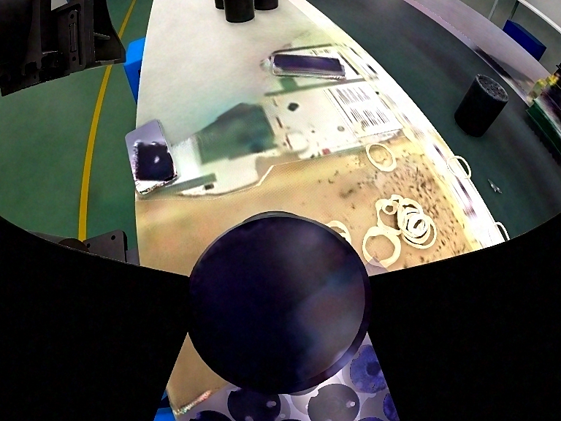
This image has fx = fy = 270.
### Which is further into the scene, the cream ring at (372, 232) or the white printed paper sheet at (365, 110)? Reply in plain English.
That's the white printed paper sheet.

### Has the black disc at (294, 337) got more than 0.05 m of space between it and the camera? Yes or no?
yes

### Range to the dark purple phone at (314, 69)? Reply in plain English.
It's about 0.411 m away.

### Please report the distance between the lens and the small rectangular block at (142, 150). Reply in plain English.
Close to 0.331 m.

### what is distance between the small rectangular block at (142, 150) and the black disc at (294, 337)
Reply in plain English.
0.347 m or so.

